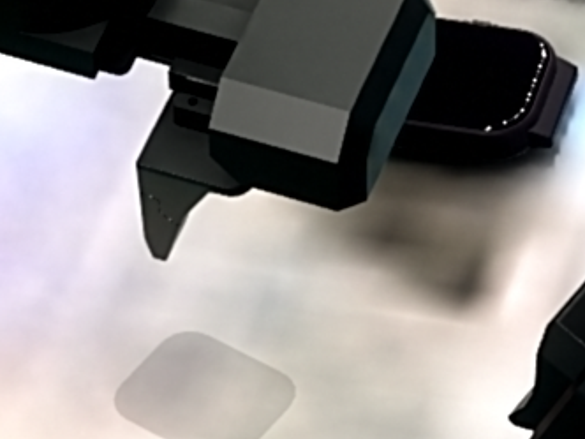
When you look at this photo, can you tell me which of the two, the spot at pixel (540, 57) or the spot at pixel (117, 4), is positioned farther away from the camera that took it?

spot at pixel (540, 57)

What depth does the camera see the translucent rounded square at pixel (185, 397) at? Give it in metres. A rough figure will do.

1.4

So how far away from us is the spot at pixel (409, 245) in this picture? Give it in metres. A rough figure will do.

1.5

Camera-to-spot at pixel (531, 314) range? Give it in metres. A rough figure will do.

1.4

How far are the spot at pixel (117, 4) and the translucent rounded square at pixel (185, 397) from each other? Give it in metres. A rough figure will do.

0.2

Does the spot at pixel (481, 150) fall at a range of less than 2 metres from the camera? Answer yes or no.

yes

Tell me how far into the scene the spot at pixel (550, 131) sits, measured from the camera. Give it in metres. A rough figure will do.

1.5

